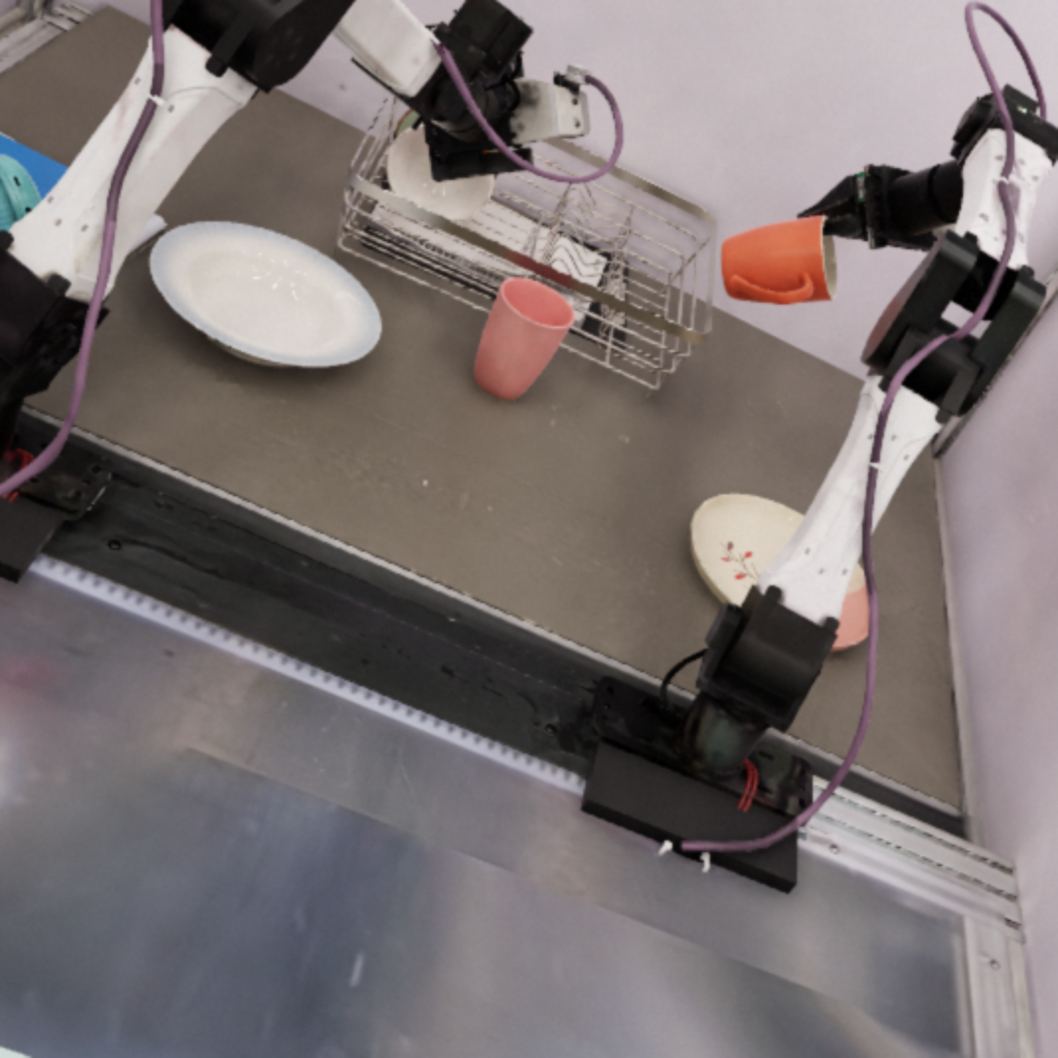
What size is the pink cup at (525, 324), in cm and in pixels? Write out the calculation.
Actual span ≈ 12.2 cm
Edge pixels: (491, 395), (545, 286)
Apparent span = √((545 − 491)² + (395 − 286)²) = 122 px
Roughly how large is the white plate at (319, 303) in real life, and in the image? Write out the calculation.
Actual span ≈ 20.9 cm
Edge pixels: (156, 243), (369, 349)
Apparent span = √((369 − 156)² + (349 − 243)²) = 238 px
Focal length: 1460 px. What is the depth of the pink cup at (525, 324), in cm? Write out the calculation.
Distance = focal length × actual span ÷ apparent span = 1460 × 12.2 ÷ 122 = 146.0 cm
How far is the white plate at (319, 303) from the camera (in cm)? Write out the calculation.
Distance = focal length × actual span ÷ apparent span = 1460 × 20.9 ÷ 238 = 128.2 cm
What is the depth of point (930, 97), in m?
1.703
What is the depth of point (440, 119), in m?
1.317
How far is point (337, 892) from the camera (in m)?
0.954
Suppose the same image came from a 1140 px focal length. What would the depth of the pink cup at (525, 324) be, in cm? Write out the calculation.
Distance = focal length × actual span ÷ apparent span = 1140 × 12.2 ÷ 122 = 114.0 cm
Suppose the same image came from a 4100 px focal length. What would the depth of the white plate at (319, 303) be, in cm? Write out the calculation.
Distance = focal length × actual span ÷ apparent span = 4100 × 20.9 ÷ 238 = 360.0 cm
